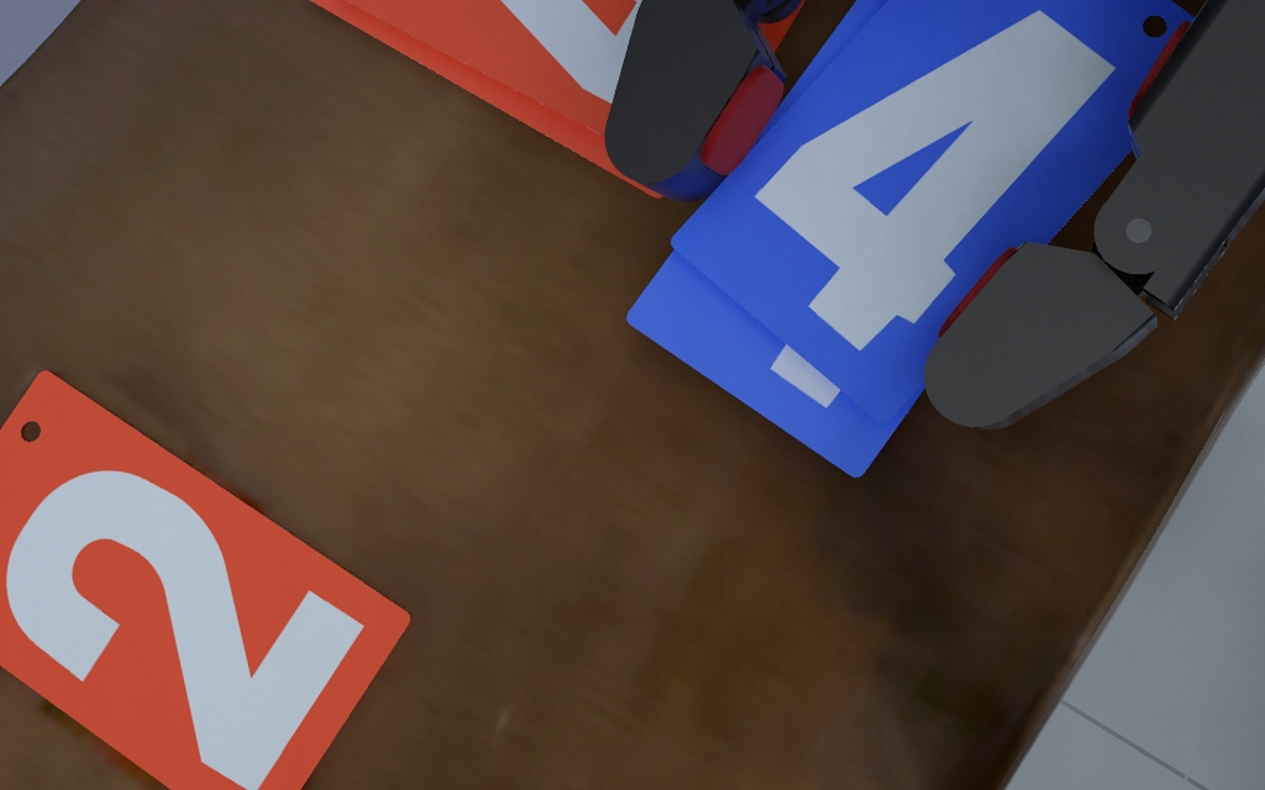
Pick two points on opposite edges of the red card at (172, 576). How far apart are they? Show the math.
True size ~ 7.9 cm
Endpoints: (76, 720), (229, 492)
Size in pixels = sqrt((229 - 76)**2 + (720 - 492)**2) = 275 px
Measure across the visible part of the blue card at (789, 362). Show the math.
True size ~ 7.8 cm
Endpoints: (657, 272), (892, 433)
Size in pixels = sqrt((892 - 657)**2 + (433 - 272)**2) = 285 px
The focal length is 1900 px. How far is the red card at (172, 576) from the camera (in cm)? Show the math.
Distance = focal length * true size / size in pixels = 1900 * 7.9 / 275 = 54.6 cm
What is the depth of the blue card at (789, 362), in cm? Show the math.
Distance = focal length * true size / size in pixels = 1900 * 7.8 / 285 = 52.0 cm
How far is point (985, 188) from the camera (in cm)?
51.4
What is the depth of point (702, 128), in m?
0.490
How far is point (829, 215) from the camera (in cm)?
51.9
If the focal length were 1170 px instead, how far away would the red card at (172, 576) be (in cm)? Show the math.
Distance = focal length * true size / size in pixels = 1170 * 7.9 / 275 = 33.6 cm
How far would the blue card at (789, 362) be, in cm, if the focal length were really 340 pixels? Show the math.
Distance = focal length * true size / size in pixels = 340 * 7.8 / 285 = 9.3 cm
